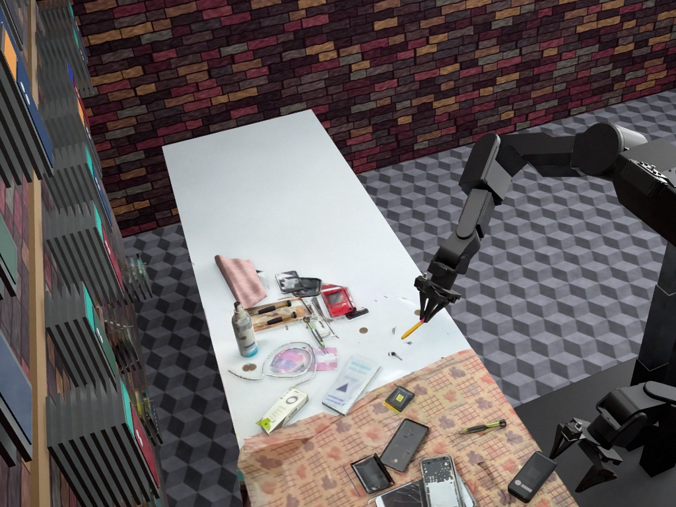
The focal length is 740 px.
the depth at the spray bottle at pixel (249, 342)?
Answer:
around 1.86 m
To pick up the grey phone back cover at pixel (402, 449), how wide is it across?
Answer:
around 0.07 m
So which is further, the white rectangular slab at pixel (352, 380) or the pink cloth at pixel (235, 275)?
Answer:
the pink cloth
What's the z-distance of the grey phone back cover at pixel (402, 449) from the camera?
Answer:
around 1.64 m
